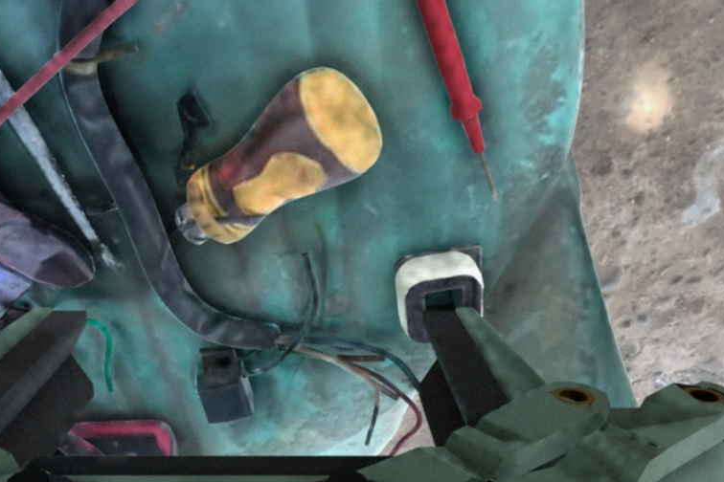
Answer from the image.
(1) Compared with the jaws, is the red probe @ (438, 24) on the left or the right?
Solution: right
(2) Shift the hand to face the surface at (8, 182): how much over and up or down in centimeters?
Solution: left by 9 cm / up by 3 cm
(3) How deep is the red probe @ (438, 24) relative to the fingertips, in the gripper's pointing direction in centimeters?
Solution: about 5 cm
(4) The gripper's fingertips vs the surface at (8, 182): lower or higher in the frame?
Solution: lower
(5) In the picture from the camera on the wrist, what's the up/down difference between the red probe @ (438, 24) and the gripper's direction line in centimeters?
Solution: up by 8 cm
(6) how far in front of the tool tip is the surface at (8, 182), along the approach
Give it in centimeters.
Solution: about 7 cm
